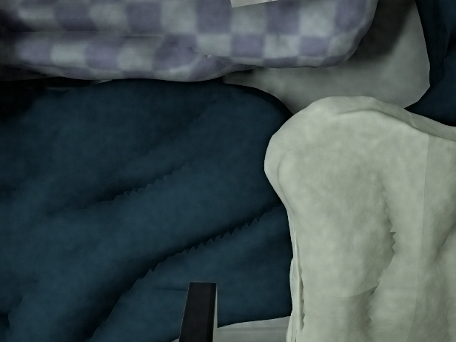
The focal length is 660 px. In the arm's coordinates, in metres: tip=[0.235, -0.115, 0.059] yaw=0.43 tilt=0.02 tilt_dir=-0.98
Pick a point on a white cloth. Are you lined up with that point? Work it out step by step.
White cloth: at (420, 211)
Where the gripper would land: (320, 209)
Gap right in the image: about 0.039 m
Gap up in the image: about -0.003 m
Image right, in the arm's axes = (cos(yaw), sin(yaw)) = (cos(0.43), sin(0.43)) = (0.909, 0.417)
Image up, in the arm's axes = (-sin(yaw), cos(yaw)) = (-0.417, 0.909)
Move = gap right * image right + gap up * image up = 0.039 * (0.909, 0.417) + (-0.003) * (-0.417, 0.909) = (0.037, 0.014) m
Target = tip + move = (0.235, -0.115) + (0.037, 0.014) = (0.272, -0.101) m
Length of the move = sqrt(0.037^2 + 0.014^2) = 0.040 m
Lined up (within 0.02 m)? 0.040 >= 0.02, so no
